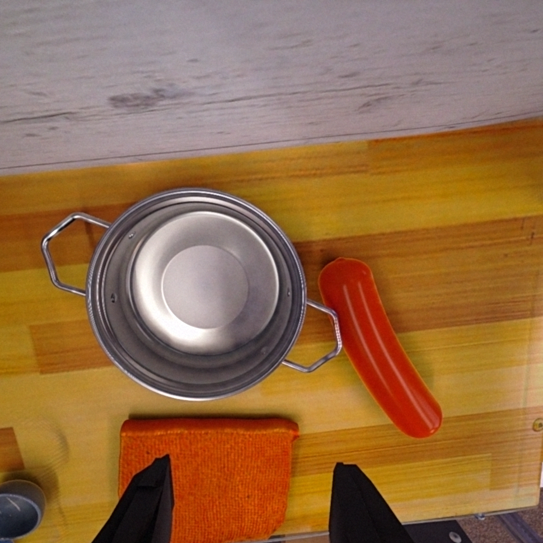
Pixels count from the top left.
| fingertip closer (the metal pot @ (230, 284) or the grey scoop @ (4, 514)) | The metal pot. |
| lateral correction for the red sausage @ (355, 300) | Right. |
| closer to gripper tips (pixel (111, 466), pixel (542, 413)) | Pixel (111, 466). |
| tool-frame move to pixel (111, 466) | Left: 3.4 in / down: 2.7 in / forward: 2.9 in. |
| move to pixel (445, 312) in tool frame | Right: 4.4 in / up: 1.0 in / forward: 3.5 in. |
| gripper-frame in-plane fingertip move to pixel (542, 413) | Right: 7.2 in / down: 1.6 in. |
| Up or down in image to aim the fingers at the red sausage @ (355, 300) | Up. |
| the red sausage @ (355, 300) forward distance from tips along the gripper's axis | 2.4 in. |
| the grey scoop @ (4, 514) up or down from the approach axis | Down. |
